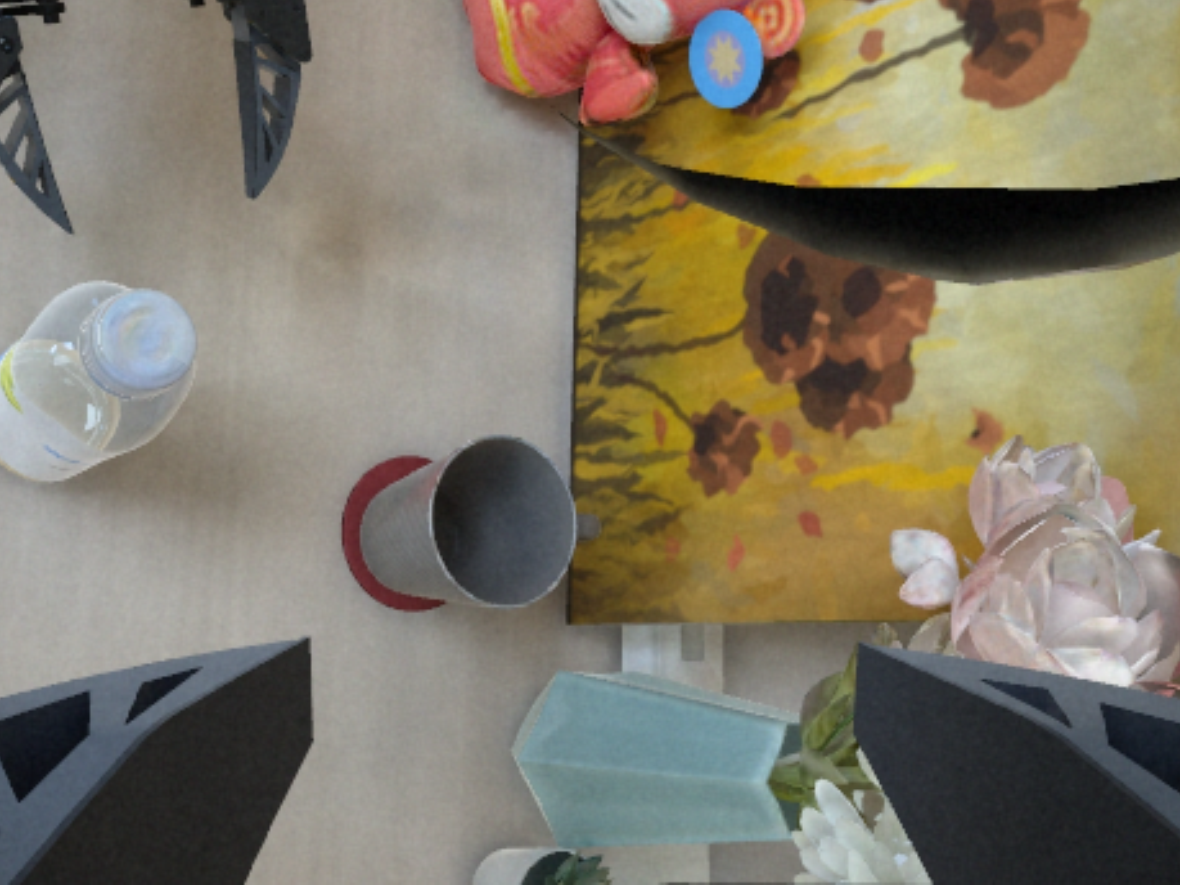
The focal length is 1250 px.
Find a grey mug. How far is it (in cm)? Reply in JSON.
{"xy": [474, 495], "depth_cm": 70.4}
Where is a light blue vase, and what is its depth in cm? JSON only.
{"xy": [579, 731], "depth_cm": 66.7}
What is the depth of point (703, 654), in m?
0.799
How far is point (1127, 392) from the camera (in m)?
0.544
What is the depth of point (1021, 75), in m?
0.605
